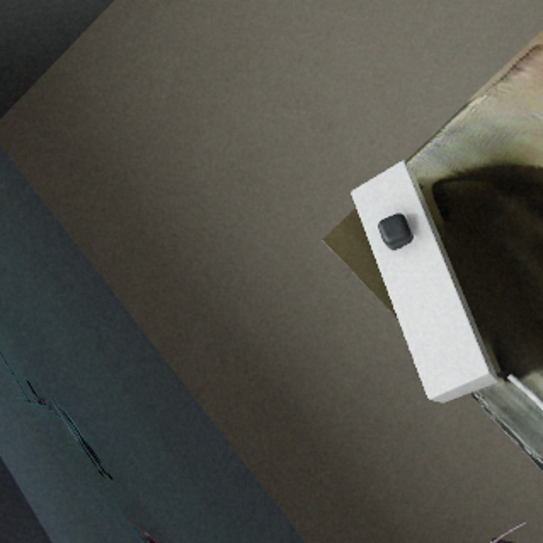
Operator: Please tell me the depth of the long white box located at column 405, row 239 as seen from the camera.
1) 17.3 centimetres 2) 78.0 centimetres 3) 36.8 centimetres
Robot: 2
Operator: depth from camera for the point at column 451, row 273
1) 78.1 centimetres 2) 138.6 centimetres
Robot: 1
Operator: Please give distance of the point at column 438, row 273 from the long white box located at column 405, row 239.
1) 0.5 centimetres 2) 0.9 centimetres 3) 3.8 centimetres 4) 1.9 centimetres
Robot: 3
Operator: What distance separates the point at column 443, row 317 from the camera?
1) 188.3 centimetres 2) 76.2 centimetres 3) 119.8 centimetres
Robot: 2
